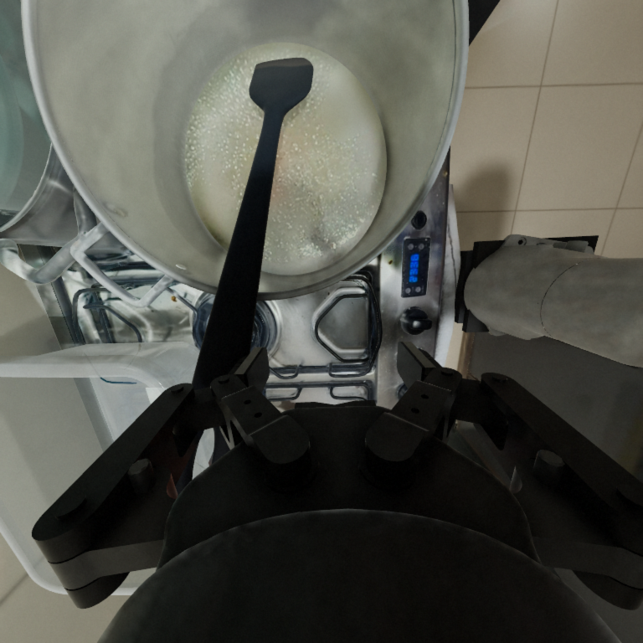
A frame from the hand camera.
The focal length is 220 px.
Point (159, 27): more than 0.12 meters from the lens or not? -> yes
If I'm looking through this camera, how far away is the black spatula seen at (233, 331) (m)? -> Roughly 0.148 meters from the viewpoint.
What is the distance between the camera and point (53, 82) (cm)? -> The camera is 15.2 centimeters from point (53, 82).
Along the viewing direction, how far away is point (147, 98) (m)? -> Depth: 0.219 meters.
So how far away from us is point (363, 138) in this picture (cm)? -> Looks like 27.0 centimeters.
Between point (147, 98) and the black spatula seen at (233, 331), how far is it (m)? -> They're about 0.262 meters apart.
